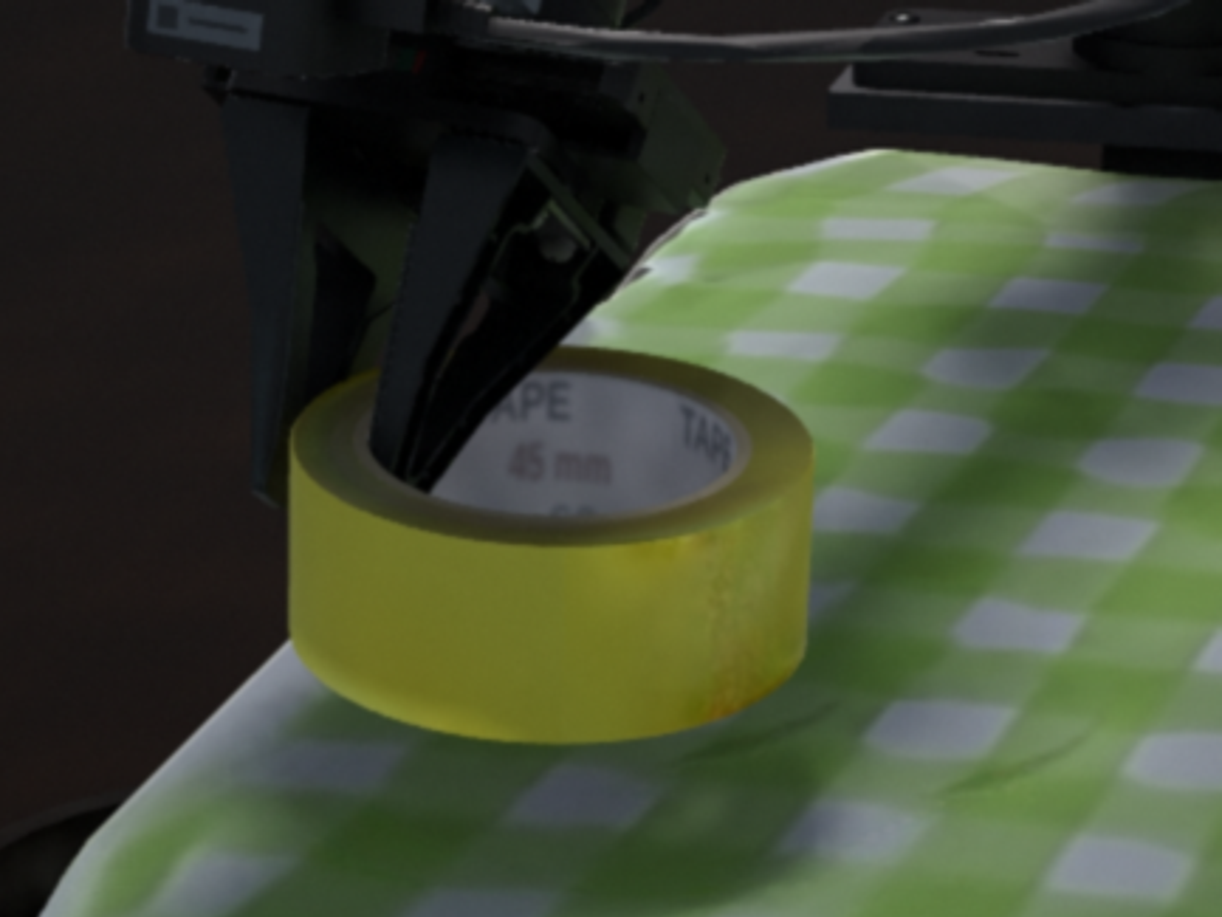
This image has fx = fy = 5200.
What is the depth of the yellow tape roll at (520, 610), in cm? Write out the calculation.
True span ≈ 10.5 cm
Edge pixels: (290, 539), (809, 548)
Apparent span = √((809 - 290)² + (548 - 539)²) = 519 px
Depth = focal length · true span / apparent span = 5200 · 10.5 / 519 = 105.2 cm
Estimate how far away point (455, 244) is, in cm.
105.3
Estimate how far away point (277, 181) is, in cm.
106.9
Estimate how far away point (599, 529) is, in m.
1.027
